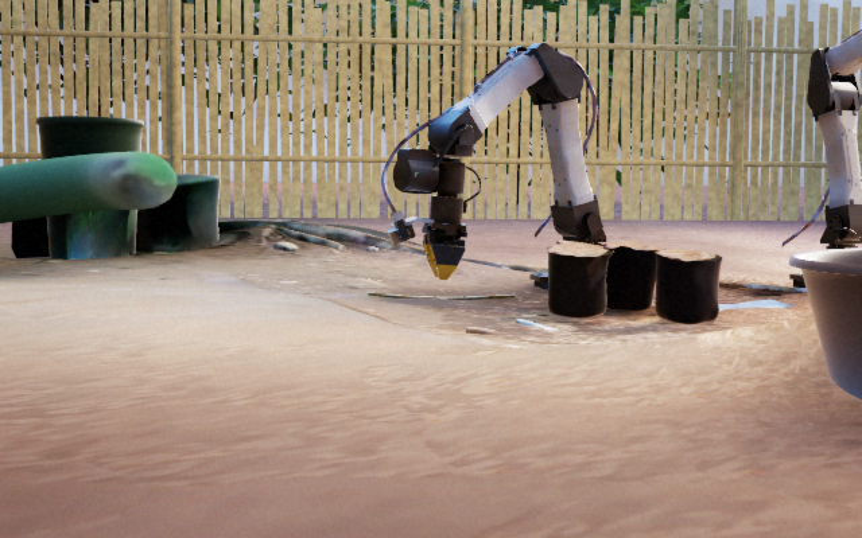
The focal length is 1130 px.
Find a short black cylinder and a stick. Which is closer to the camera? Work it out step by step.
Short black cylinder: at (675, 281), depth ~ 166.4 cm
Stick: at (311, 238), depth ~ 240.8 cm
Depths: 166.4 < 240.8
Closer to the camera: short black cylinder
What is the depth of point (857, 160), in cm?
227.3
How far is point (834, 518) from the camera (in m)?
0.709
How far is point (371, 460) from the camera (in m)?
0.839
